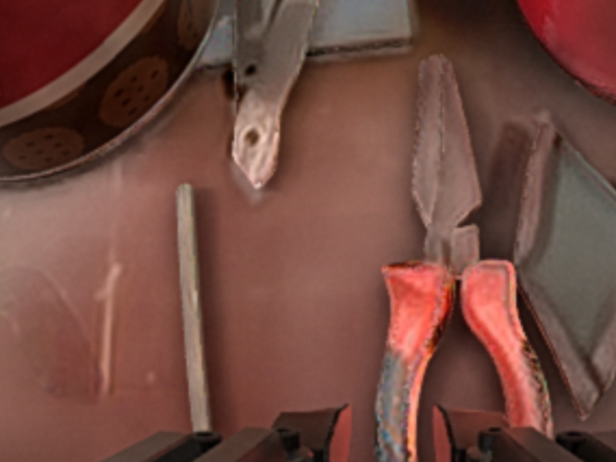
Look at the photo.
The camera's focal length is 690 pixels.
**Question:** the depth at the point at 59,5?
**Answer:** 17.1 centimetres.

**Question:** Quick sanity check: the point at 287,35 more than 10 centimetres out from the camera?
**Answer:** Yes.

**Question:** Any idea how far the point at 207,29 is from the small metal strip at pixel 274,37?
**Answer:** 2.6 centimetres.

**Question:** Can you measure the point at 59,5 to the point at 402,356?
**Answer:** 13.6 centimetres.

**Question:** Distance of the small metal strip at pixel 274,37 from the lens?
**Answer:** 24.1 centimetres.

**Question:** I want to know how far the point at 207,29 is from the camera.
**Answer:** 24.4 centimetres.

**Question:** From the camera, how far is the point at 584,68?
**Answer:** 21.6 centimetres.

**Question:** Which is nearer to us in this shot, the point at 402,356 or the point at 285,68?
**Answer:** The point at 402,356.

